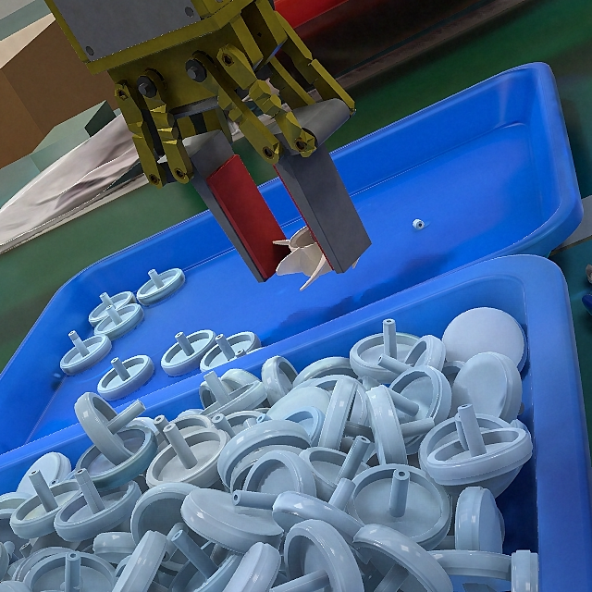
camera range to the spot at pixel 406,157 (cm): 72
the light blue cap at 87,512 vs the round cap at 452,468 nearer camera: round cap
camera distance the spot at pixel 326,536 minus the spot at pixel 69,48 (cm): -130
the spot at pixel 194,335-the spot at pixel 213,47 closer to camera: spot at pixel 213,47
